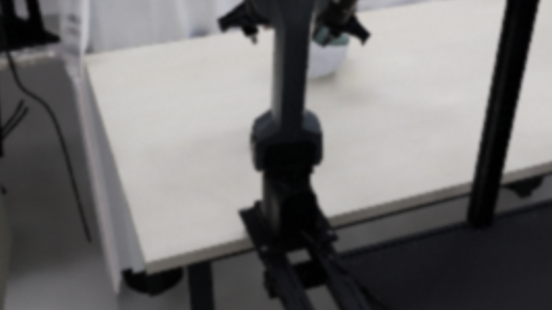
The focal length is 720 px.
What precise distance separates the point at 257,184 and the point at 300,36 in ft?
1.470

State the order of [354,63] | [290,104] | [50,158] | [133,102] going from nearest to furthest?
[290,104] → [133,102] → [354,63] → [50,158]

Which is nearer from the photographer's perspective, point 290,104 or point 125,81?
point 290,104

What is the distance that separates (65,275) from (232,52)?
0.898m

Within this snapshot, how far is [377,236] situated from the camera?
2227 millimetres

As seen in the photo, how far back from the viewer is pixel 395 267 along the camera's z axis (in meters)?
1.066

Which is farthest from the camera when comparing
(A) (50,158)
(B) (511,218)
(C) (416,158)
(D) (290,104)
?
(A) (50,158)

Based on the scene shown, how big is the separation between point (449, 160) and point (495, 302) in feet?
1.146

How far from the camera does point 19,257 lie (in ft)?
7.090

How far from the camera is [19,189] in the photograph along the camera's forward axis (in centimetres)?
242.7

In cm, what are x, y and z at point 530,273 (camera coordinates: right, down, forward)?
(37.5, 17.5, 105.4)

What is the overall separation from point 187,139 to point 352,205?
0.354m

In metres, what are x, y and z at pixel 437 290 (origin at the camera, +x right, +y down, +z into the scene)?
(0.231, 0.194, 1.029)

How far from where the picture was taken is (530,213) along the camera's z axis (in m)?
1.173

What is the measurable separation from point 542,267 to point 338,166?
0.389 metres

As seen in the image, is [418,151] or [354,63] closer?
[418,151]

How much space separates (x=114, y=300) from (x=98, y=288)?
2.87 inches

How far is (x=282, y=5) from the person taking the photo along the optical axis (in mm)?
819

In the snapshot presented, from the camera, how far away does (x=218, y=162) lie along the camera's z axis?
1294 millimetres

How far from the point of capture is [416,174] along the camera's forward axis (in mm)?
1261

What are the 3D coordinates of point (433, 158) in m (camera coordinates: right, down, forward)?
(0.287, 0.005, 1.301)

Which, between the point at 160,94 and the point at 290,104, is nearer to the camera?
the point at 290,104

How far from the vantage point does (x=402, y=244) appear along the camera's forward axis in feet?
3.682
